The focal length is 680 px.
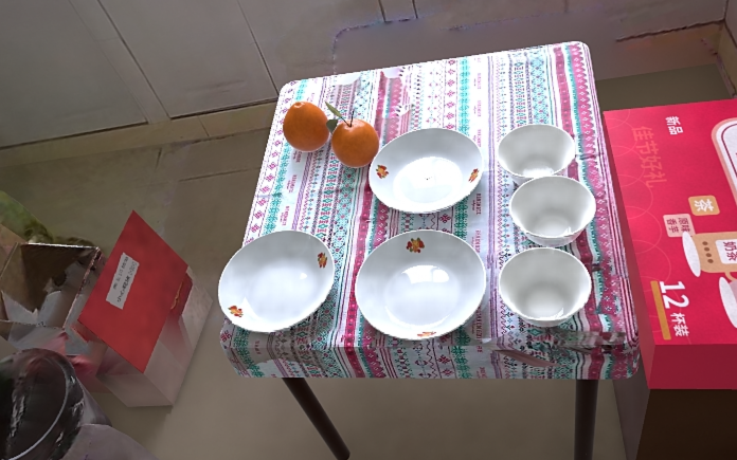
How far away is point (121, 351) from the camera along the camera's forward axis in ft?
4.608

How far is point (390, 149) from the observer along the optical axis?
1106mm

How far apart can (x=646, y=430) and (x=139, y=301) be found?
1015 millimetres

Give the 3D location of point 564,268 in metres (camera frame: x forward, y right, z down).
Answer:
(0.887, 0.249, 0.048)

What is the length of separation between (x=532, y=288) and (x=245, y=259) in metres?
0.422

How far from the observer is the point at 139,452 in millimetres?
1385

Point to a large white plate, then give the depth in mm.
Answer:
[258,281], 1022 mm

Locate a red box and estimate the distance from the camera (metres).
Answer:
(137, 325), 1.451 metres

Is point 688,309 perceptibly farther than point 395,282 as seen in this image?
No

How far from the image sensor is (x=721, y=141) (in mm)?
1009

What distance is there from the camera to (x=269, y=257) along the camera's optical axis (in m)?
1.041

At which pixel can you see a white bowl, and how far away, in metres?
(542, 281), 0.911 metres

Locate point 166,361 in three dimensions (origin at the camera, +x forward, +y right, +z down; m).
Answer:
(1.532, -0.460, 0.299)

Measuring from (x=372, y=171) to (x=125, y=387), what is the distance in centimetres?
82.9

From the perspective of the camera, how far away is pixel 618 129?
1067mm

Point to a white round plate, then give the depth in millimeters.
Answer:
[446, 269], 965 millimeters

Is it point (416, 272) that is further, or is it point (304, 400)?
point (304, 400)

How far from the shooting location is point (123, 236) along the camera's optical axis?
1.454 meters

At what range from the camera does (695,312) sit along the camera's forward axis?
867 mm

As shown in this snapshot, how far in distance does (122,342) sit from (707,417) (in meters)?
1.080

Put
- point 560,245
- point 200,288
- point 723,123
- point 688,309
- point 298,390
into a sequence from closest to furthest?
point 688,309
point 560,245
point 723,123
point 298,390
point 200,288
